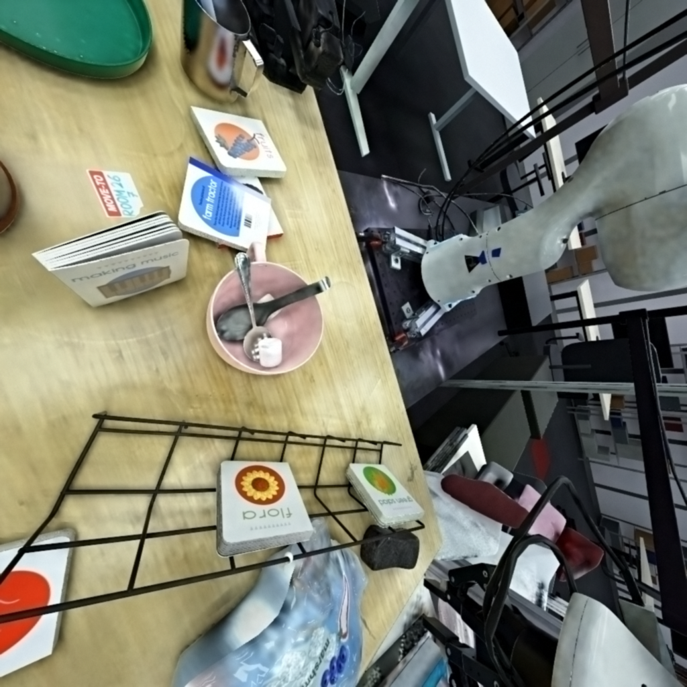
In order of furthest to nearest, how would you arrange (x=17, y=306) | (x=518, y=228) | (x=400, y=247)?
(x=400, y=247)
(x=518, y=228)
(x=17, y=306)

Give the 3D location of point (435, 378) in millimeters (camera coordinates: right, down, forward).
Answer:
(269, 103, 663)

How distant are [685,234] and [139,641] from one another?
754 mm

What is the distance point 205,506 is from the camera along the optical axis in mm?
267

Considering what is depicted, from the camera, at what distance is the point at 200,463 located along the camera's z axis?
26.8 centimetres

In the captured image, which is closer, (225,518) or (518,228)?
(225,518)

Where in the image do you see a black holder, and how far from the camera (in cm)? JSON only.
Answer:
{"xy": [37, 612], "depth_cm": 12.8}

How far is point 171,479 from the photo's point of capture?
0.824 feet

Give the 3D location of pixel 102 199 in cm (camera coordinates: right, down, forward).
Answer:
(-26.0, -15.5, 24.3)

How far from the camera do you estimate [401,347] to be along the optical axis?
1.861 ft

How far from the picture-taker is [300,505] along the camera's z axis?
0.849 ft

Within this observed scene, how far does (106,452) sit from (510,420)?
210.2 cm

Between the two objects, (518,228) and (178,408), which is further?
(518,228)

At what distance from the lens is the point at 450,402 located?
1.90m

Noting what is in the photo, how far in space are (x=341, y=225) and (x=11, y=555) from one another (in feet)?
1.79

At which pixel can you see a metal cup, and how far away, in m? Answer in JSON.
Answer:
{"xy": [223, 64], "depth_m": 0.287}

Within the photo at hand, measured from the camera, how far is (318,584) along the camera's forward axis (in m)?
0.27

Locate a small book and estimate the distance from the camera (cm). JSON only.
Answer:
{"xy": [263, 488], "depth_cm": 26.0}

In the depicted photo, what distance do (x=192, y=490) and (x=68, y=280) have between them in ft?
0.77

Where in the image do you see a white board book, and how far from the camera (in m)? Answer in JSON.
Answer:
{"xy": [243, 135], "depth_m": 0.327}

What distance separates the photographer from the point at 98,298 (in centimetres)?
21.7
